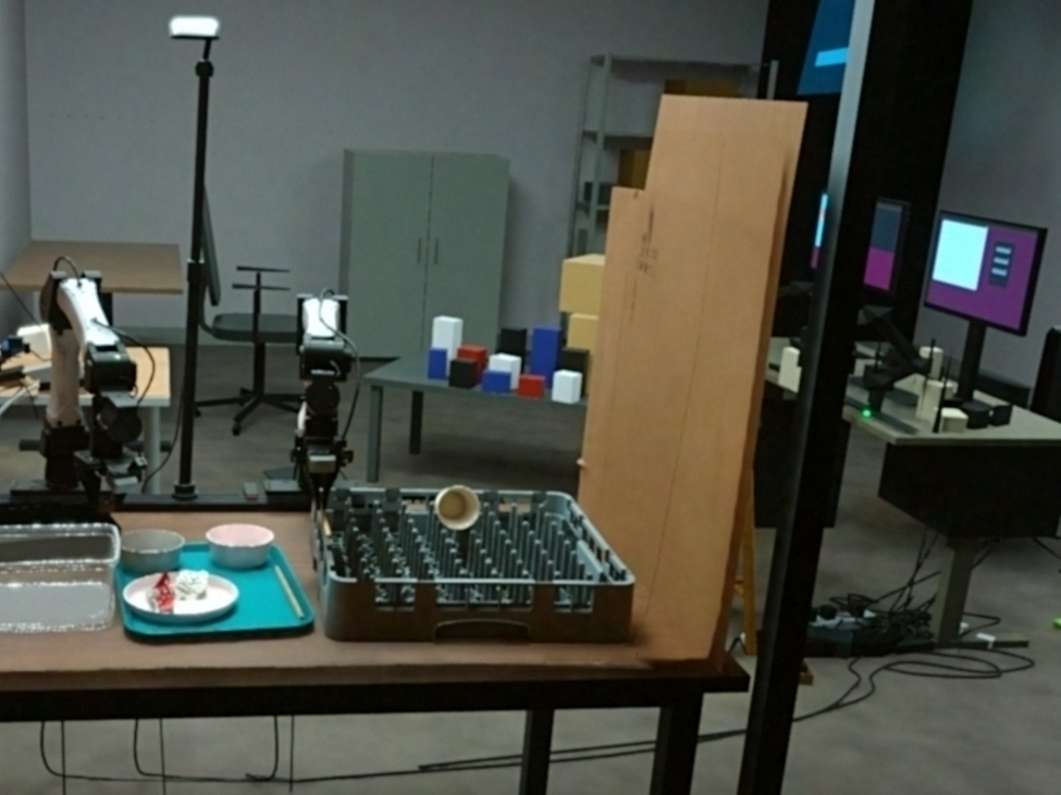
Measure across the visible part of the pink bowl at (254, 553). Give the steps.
Real span ≈ 10.9 cm
Opposite edges: (209, 546), (270, 546)
Span in the image = 270 − 209 = 61 px
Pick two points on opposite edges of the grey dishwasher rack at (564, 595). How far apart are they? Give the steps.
Real span ≈ 51.8 cm
Opposite edges: (313, 565), (625, 567)
Span in the image = √((625 − 313)² + (567 − 565)²) = 312 px
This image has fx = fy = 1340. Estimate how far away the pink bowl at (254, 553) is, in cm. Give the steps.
Distance from the camera = focal length × real span ÷ span in the image = 1340 × 10.9 ÷ 61 = 239.4 cm
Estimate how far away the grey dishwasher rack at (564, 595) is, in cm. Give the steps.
Distance from the camera = focal length × real span ÷ span in the image = 1340 × 51.8 ÷ 312 = 222.5 cm
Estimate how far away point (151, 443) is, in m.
4.26
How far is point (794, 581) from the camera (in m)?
2.01
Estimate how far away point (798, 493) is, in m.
1.96
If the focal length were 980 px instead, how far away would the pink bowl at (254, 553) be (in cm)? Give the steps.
Distance from the camera = focal length × real span ÷ span in the image = 980 × 10.9 ÷ 61 = 175.1 cm
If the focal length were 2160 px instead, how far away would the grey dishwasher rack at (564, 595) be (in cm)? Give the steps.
Distance from the camera = focal length × real span ÷ span in the image = 2160 × 51.8 ÷ 312 = 358.6 cm
